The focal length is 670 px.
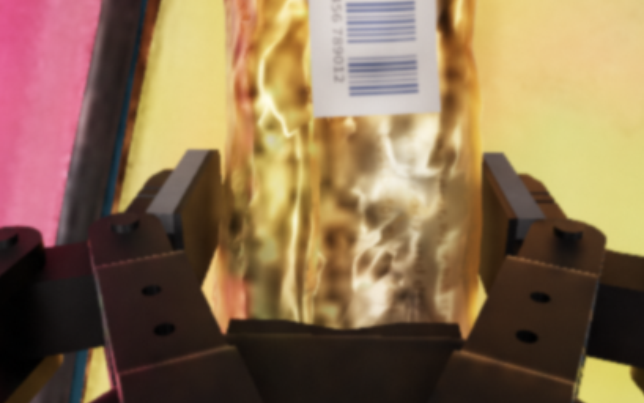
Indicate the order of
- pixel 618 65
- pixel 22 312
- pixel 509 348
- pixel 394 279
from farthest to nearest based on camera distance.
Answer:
1. pixel 618 65
2. pixel 394 279
3. pixel 22 312
4. pixel 509 348

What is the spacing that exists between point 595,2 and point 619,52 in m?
0.02

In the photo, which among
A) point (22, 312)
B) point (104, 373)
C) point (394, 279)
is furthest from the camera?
point (104, 373)

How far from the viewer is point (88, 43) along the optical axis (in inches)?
8.23

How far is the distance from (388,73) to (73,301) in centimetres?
7.1

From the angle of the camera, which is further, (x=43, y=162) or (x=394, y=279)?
(x=43, y=162)

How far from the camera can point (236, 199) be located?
0.447ft

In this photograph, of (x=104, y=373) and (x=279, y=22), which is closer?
(x=279, y=22)

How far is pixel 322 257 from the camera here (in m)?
0.13

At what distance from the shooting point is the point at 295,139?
0.13m

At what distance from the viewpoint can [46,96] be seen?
0.21 m

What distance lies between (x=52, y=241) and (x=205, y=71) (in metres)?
0.07

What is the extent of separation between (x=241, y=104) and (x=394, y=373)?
6.9 cm

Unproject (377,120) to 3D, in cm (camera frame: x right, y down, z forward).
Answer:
(1.1, -1.6, 13.1)

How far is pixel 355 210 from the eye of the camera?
0.13 m

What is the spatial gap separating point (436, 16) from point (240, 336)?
7.5cm

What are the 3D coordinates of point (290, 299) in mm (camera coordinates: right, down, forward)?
(-6, 18, 128)

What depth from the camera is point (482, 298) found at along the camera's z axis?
218mm

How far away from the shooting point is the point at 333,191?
12.9 centimetres

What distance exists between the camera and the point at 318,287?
0.423 ft

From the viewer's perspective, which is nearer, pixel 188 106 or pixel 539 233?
pixel 539 233

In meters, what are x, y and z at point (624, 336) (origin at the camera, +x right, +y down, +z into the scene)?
(0.048, 0.021, 0.108)

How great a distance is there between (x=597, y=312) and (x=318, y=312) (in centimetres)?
4.9
